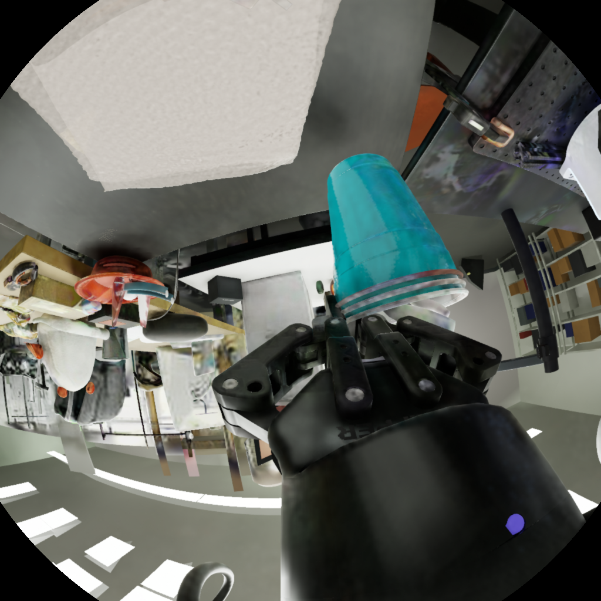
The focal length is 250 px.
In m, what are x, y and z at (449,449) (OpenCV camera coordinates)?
(0.026, 0.026, 0.032)

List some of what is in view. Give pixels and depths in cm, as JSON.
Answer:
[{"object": "small carton", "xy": [41, 292], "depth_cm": 26.1}, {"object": "small black box", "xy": [226, 288], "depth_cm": 74.4}, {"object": "clamp", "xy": [439, 78], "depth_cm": 14.2}, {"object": "dark case", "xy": [165, 326], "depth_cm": 59.9}, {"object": "blue cups", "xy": [405, 280], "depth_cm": 11.8}, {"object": "red bowl", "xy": [87, 287], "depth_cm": 31.9}]

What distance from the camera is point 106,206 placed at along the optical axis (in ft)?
0.75

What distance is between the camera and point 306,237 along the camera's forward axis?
2.170ft

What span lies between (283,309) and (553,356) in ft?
2.40

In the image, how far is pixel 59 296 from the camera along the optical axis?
0.30 meters

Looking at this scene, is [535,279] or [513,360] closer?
[535,279]

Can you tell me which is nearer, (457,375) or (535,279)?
(457,375)

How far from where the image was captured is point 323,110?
18.0 cm

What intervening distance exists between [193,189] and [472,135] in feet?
1.07

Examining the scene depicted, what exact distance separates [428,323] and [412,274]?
0.03m

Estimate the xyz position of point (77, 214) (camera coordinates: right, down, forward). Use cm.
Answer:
(-28.7, -11.1, 21.5)

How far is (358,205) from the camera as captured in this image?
0.15 m

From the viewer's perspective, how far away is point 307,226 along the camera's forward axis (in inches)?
53.75

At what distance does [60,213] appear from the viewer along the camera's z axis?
0.649ft

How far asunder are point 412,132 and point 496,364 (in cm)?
131.5

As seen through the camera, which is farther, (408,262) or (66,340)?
(66,340)

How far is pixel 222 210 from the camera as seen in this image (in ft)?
1.00
